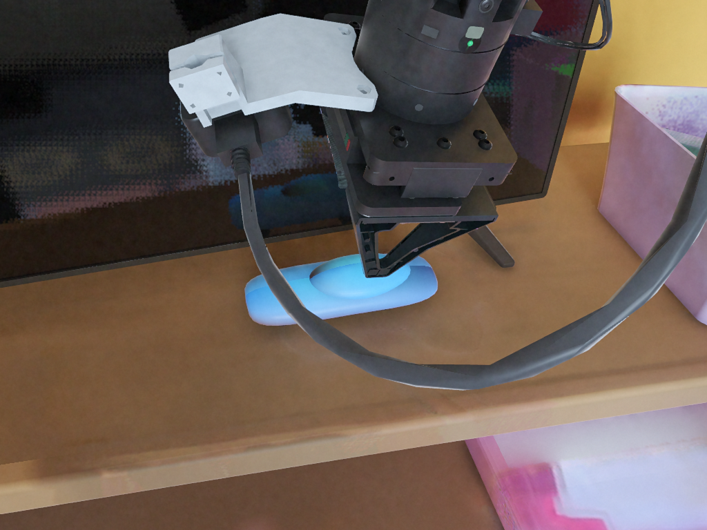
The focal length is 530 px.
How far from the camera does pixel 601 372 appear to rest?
331 mm

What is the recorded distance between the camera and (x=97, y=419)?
304mm

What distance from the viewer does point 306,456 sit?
30.1cm

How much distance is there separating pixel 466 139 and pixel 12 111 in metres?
0.243

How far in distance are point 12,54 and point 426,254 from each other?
0.960 feet

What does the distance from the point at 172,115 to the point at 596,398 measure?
304 millimetres

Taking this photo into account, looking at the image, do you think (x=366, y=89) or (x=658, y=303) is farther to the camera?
(x=658, y=303)

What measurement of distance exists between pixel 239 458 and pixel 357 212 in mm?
162

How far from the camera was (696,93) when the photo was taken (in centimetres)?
41.9

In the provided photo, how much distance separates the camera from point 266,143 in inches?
13.33

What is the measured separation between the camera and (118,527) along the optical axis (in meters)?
0.404

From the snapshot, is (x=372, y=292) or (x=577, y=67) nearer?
(x=372, y=292)

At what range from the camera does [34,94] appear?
0.284 m

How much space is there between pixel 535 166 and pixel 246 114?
10.94 inches

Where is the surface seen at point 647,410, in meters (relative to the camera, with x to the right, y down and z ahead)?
(0.187, 0.092, 0.335)

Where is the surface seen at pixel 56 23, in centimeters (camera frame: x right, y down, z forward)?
(-15.0, -12.2, 26.7)

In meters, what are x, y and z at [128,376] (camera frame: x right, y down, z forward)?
(-0.139, 0.069, 0.327)

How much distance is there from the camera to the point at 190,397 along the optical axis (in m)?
0.316

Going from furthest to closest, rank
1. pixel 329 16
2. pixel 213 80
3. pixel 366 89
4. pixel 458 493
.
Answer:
pixel 458 493 → pixel 329 16 → pixel 366 89 → pixel 213 80

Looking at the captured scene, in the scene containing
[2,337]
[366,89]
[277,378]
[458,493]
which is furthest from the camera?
[458,493]

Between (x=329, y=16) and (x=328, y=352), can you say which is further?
(x=328, y=352)

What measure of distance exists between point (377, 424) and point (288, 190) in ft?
0.545

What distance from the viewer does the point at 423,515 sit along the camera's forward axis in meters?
0.412
